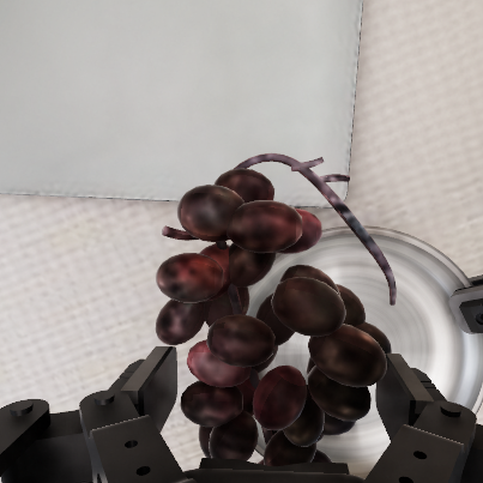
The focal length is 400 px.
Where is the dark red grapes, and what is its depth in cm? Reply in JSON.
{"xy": [213, 207], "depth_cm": 12.2}
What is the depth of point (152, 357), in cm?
13.6
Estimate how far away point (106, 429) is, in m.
0.084
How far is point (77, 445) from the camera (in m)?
0.100
